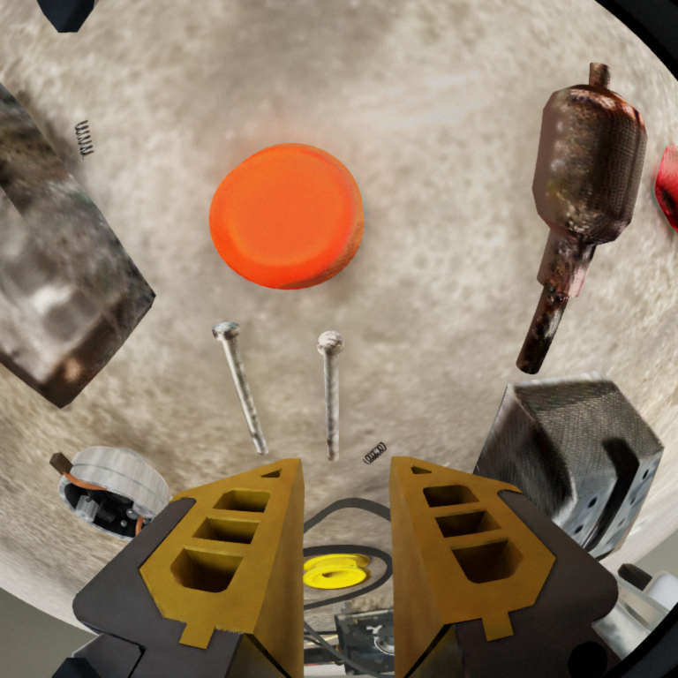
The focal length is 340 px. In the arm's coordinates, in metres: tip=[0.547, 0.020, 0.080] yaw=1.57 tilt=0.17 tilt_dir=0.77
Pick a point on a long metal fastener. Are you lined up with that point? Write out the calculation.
Long metal fastener: at (334, 344)
Spot straight below the gripper: (334, 394)
Error right in the image: about 0.001 m
Error up in the image: about 0.022 m
Image right, in the arm's axes = (cos(yaw), sin(yaw)) = (cos(1.57), sin(1.57)) = (0.001, 1.000)
Image up, in the arm's axes = (-sin(yaw), cos(yaw)) = (-1.000, 0.001)
Move = error right * image right + error up * image up = 0.001 * (0.001, 1.000) + 0.022 * (-1.000, 0.001) = (-0.022, 0.001) m
Target = tip + move = (0.547, 0.020) + (-0.022, 0.001) = (0.525, 0.021) m
Length of the move = sqrt((-0.022)^2 + 0.001^2) = 0.022 m
Lined up (within 0.02 m)? 0.022 >= 0.02, so no
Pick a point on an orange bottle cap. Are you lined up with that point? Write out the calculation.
Orange bottle cap: at (262, 237)
Spot straight below the gripper: (334, 394)
Error right in the image: about -0.016 m
Error up in the image: about 0.060 m
Image right, in the arm's axes = (cos(yaw), sin(yaw)) = (cos(1.57), sin(1.57)) = (0.001, 1.000)
Image up, in the arm's axes = (-sin(yaw), cos(yaw)) = (-1.000, 0.001)
Move = error right * image right + error up * image up = -0.016 * (0.001, 1.000) + 0.060 * (-1.000, 0.001) = (-0.060, -0.016) m
Target = tip + move = (0.547, 0.020) + (-0.060, -0.016) = (0.487, 0.004) m
Length of the move = sqrt((-0.060)^2 + (-0.016)^2) = 0.062 m
Lined up (within 0.02 m)? 0.062 >= 0.02, so no
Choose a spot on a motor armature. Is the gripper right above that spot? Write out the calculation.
Motor armature: at (602, 175)
Spot straight below the gripper: (334, 394)
Error right in the image: about 0.071 m
Error up in the image: about 0.081 m
Image right, in the arm's axes = (cos(yaw), sin(yaw)) = (cos(1.57), sin(1.57)) = (0.001, 1.000)
Image up, in the arm's axes = (-sin(yaw), cos(yaw)) = (-1.000, 0.001)
Move = error right * image right + error up * image up = 0.071 * (0.001, 1.000) + 0.081 * (-1.000, 0.001) = (-0.081, 0.071) m
Target = tip + move = (0.547, 0.020) + (-0.081, 0.071) = (0.466, 0.091) m
Length of the move = sqrt((-0.081)^2 + 0.071^2) = 0.108 m
Lined up (within 0.02 m)? 0.108 >= 0.02, so no
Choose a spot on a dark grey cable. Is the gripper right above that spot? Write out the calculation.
Dark grey cable: at (364, 503)
Spot straight below the gripper: (334, 394)
Error right in the image: about 0.011 m
Error up in the image: about -0.066 m
Image right, in the arm's axes = (cos(yaw), sin(yaw)) = (cos(1.57), sin(1.57)) = (0.001, 1.000)
Image up, in the arm's axes = (-sin(yaw), cos(yaw)) = (-1.000, 0.001)
Move = error right * image right + error up * image up = 0.011 * (0.001, 1.000) + (-0.066) * (-1.000, 0.001) = (0.066, 0.011) m
Target = tip + move = (0.547, 0.020) + (0.066, 0.011) = (0.613, 0.031) m
Length of the move = sqrt(0.066^2 + 0.011^2) = 0.067 m
Lined up (within 0.02 m)? 0.067 >= 0.02, so no
